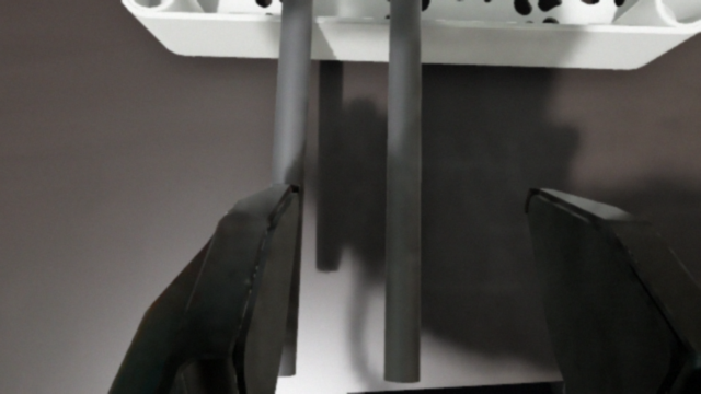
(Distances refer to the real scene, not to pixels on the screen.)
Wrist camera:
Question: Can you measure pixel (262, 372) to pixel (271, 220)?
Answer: Roughly 22 mm

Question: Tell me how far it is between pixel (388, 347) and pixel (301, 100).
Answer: Roughly 69 mm

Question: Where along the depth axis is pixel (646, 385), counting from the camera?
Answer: Roughly 63 mm

